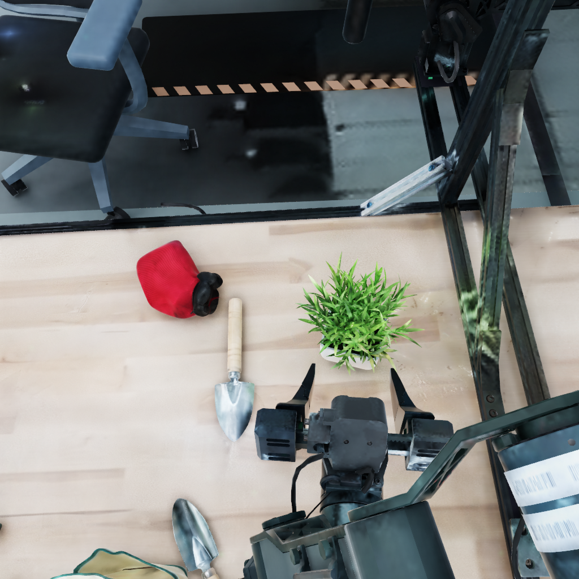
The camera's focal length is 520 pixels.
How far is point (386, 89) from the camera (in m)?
1.99
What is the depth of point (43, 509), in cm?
57.1
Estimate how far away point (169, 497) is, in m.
0.57
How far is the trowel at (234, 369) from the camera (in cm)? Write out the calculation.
Physical span ≈ 17.3 cm
Edge pixels: (234, 298), (234, 441)
Apparent span = 441 - 298 = 143 px
Distance = focal length × physical span / apparent span = 520 × 17.3 / 143 = 62.9 cm
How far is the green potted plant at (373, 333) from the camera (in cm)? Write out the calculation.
Physical span ≈ 12.4 cm
Edge pixels: (337, 271), (396, 371)
Apparent span = √((396 - 337)² + (371 - 271)²) = 116 px
Distance = focal length × physical span / apparent span = 520 × 12.4 / 116 = 55.6 cm
